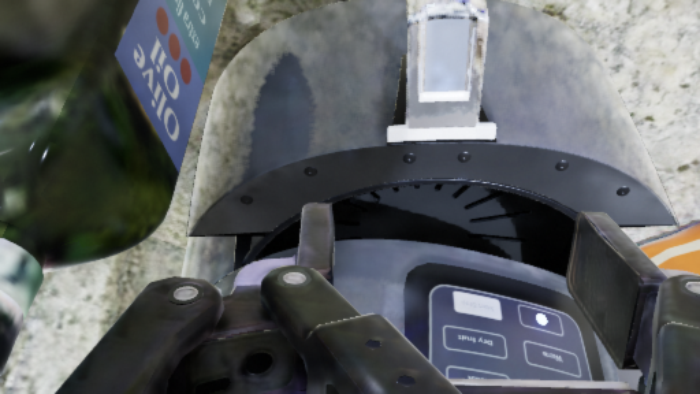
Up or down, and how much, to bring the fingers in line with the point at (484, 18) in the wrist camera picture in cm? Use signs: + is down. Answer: -4.0
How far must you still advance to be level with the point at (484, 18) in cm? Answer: 10.8
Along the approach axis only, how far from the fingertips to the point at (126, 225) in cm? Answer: 5.6
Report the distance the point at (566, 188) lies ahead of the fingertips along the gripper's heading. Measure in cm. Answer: 13.3
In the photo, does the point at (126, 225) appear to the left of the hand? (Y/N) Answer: Y.
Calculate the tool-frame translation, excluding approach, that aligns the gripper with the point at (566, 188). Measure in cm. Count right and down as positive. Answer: [+7.7, +4.0]
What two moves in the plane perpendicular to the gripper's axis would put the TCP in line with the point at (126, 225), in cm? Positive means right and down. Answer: [-10.0, +2.2]
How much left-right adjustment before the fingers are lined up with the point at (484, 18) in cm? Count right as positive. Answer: +2.8
